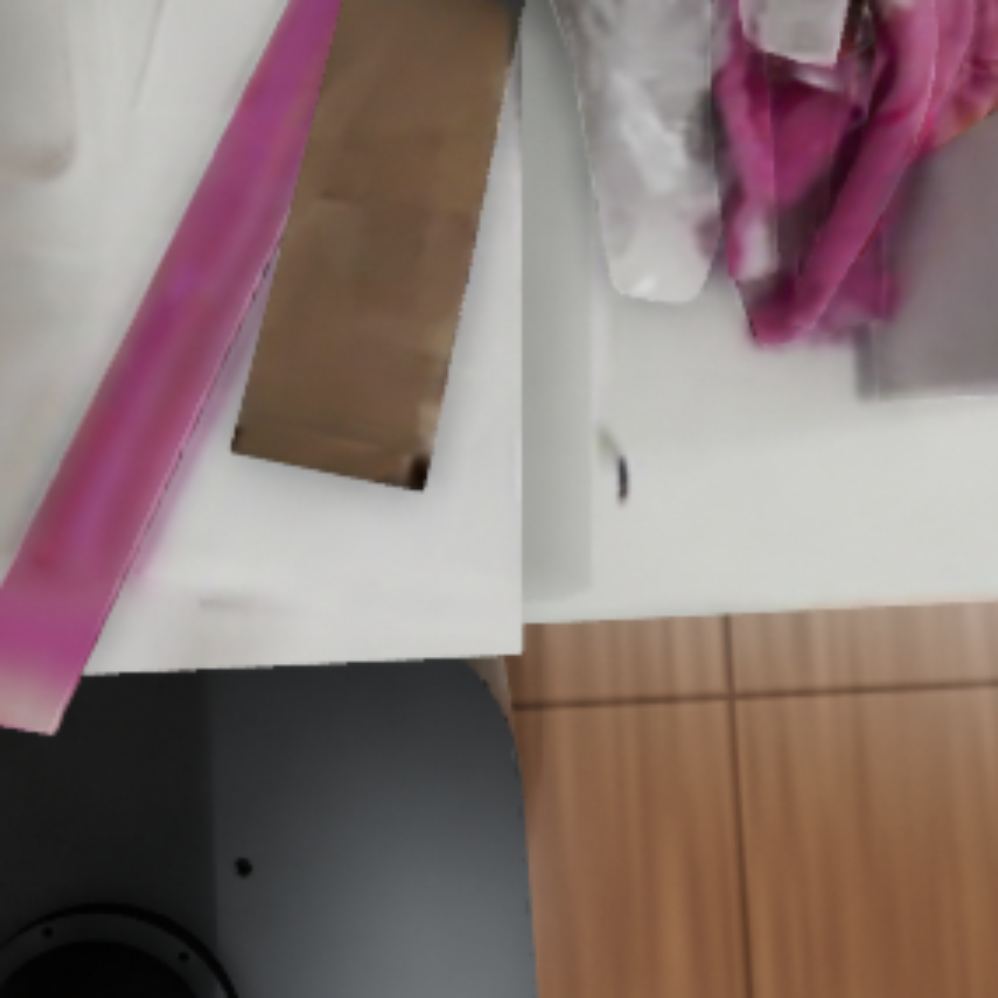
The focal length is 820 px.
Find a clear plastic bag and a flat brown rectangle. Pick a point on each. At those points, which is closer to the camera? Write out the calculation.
Clear plastic bag: pixel (625, 47), depth: about 26.2 cm
Flat brown rectangle: pixel (411, 243), depth: about 22.3 cm
Comparison: 22.3 < 26.2
Closer: flat brown rectangle
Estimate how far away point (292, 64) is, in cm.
22.7
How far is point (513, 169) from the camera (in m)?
0.233
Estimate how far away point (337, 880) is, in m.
0.544
